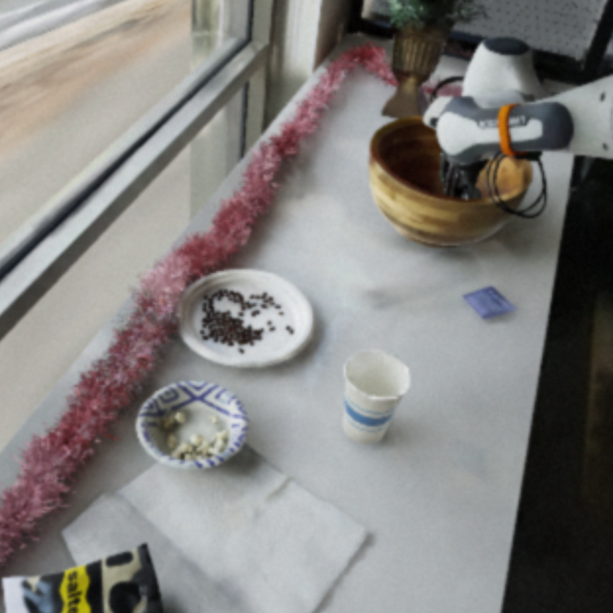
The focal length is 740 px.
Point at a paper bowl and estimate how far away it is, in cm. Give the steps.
Pixel: (207, 397)
Edge pixels: (135, 425), (249, 425)
Apparent size = 249 − 135 = 114 px
Physical size ≈ 15.1 cm
Depth = focal length × physical size ÷ apparent size = 740 × 15.1 ÷ 114 = 98.0 cm
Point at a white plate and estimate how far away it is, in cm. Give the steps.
Pixel: (264, 350)
Edge pixels: (178, 318), (315, 318)
Apparent size = 315 − 178 = 137 px
Physical size ≈ 21.7 cm
Depth = focal length × physical size ÷ apparent size = 740 × 21.7 ÷ 137 = 117.2 cm
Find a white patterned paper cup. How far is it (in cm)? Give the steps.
Pixel: (370, 384)
Edge pixels: (377, 349), (377, 442)
Apparent size = 442 − 349 = 93 px
Physical size ≈ 13.0 cm
Depth = focal length × physical size ÷ apparent size = 740 × 13.0 ÷ 93 = 103.4 cm
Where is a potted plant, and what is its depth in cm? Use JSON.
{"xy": [433, 24], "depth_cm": 161.3}
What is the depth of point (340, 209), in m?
1.460
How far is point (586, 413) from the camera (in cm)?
220.2
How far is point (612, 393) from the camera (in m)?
2.268
